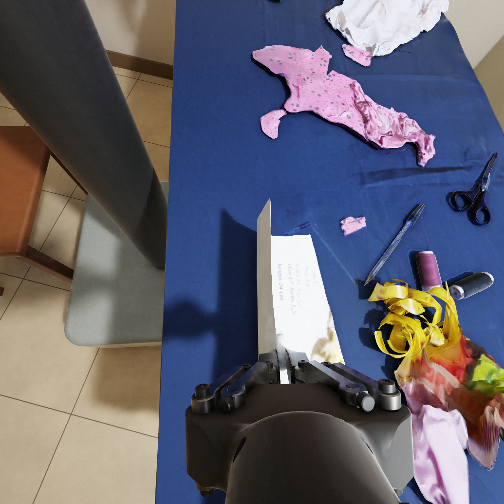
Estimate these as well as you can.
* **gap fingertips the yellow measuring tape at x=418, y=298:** 196 millimetres
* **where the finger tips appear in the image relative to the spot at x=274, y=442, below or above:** Above
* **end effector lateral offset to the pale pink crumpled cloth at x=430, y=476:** Right by 153 millimetres
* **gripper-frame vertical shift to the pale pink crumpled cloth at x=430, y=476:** Down by 138 millimetres
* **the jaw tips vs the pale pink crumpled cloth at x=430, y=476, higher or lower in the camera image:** Higher
